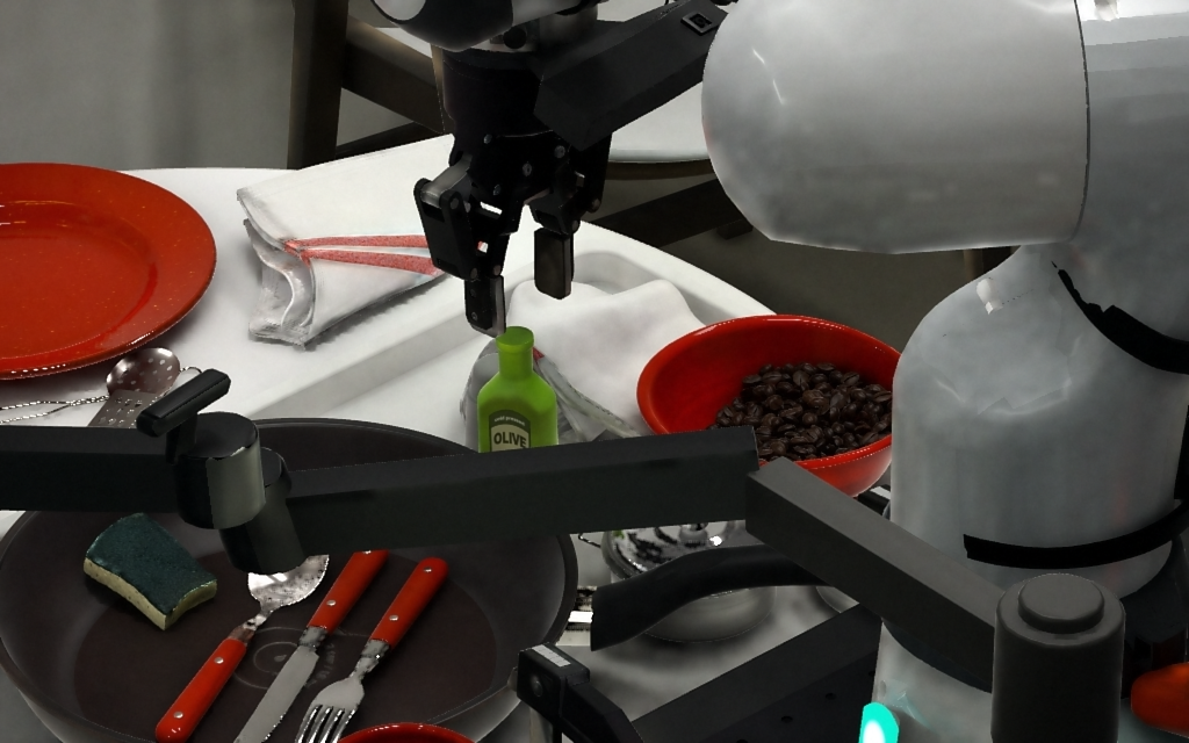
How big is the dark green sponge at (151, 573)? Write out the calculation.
Real span ≈ 6.6 cm
Endpoints: (103, 532), (191, 607)
Apparent span = sqrt((191 - 103)^2 + (607 - 532)^2) = 116 px
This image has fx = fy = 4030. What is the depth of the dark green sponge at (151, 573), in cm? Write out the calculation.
Depth = focal length * real span / apparent span = 4030 * 6.6 / 116 = 229.3 cm
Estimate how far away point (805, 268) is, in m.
3.945
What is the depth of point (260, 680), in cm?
212.7
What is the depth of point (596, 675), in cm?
213.4
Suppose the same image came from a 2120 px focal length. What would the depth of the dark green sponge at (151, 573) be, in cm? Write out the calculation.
Depth = focal length * real span / apparent span = 2120 * 6.6 / 116 = 120.6 cm
